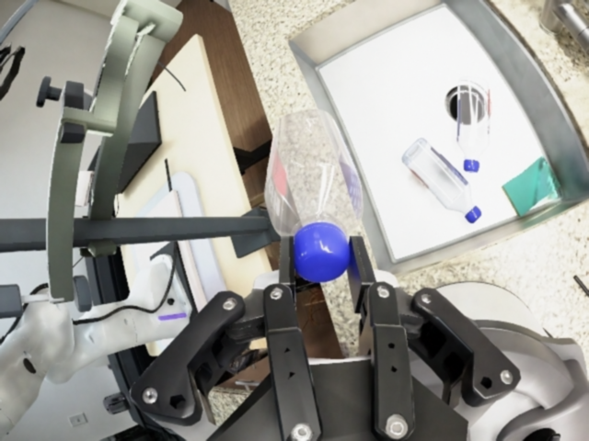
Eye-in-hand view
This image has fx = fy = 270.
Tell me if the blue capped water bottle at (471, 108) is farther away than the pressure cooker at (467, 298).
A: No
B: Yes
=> B
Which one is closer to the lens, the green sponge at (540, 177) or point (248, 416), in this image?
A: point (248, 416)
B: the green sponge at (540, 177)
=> A
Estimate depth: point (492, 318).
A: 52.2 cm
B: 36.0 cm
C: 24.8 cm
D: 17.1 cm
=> D
